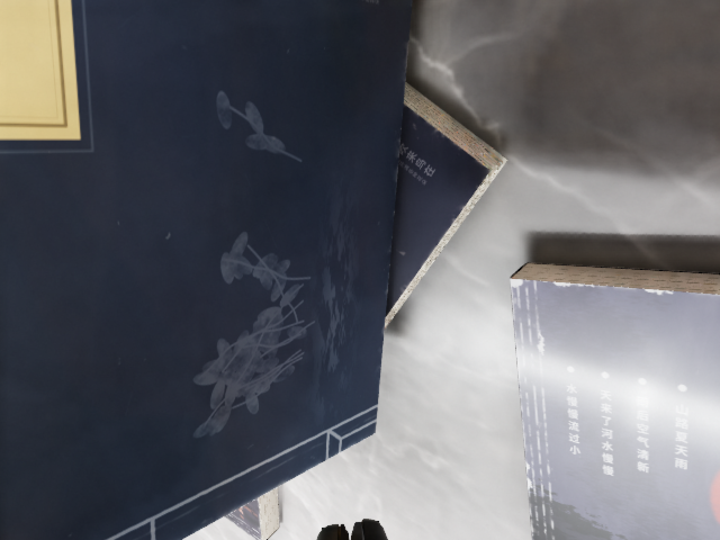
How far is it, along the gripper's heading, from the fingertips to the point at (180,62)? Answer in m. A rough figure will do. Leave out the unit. 0.04
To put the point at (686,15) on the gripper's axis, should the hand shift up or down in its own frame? up
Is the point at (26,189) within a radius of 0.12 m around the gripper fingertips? yep
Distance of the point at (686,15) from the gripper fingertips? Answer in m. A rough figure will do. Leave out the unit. 0.12
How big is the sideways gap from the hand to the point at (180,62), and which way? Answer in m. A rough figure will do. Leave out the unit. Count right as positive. -0.03
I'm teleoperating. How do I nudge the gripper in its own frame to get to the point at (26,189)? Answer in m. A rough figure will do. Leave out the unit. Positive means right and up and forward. [-0.05, 0.06, 0.02]
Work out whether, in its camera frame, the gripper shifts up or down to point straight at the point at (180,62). up
